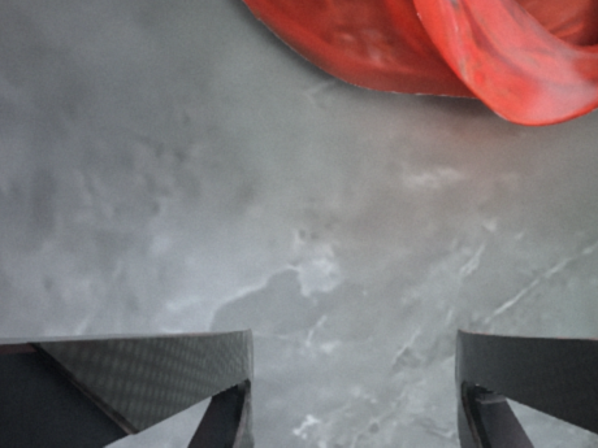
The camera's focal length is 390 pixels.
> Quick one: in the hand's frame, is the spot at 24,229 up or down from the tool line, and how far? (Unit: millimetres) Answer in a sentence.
It's 10 millimetres up in the gripper's frame.
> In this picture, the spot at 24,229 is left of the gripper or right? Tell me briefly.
From what I can see, left.
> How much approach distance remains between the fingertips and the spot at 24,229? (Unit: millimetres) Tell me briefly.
Approx. 130 millimetres.
